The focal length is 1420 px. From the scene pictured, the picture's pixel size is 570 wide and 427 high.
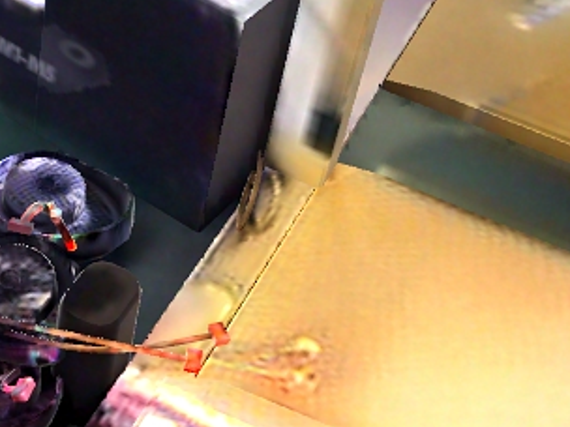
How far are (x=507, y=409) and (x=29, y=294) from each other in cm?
24.6

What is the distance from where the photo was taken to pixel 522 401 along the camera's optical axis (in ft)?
2.385

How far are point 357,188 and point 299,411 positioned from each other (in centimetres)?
17.1

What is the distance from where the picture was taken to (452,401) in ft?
2.356

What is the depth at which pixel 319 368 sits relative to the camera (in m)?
0.717

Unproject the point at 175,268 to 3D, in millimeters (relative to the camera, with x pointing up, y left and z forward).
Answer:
(-31, 62, 800)

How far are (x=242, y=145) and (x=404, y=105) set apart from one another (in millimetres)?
137

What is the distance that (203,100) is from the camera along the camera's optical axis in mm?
762

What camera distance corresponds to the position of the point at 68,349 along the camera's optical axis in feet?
2.139

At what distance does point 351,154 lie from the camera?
858 mm

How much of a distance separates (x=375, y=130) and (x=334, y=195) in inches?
3.21

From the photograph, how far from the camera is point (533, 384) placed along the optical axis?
0.737m

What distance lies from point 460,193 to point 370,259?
0.100 metres

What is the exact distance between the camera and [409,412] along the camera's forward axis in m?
0.708

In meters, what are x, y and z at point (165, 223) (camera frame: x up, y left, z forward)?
(-0.006, 0.069, 0.824)

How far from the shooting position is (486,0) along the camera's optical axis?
976 millimetres

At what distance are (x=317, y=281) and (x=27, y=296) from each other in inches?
6.39

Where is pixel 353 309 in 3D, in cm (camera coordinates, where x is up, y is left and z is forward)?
(-5.1, -3.6, 74.9)
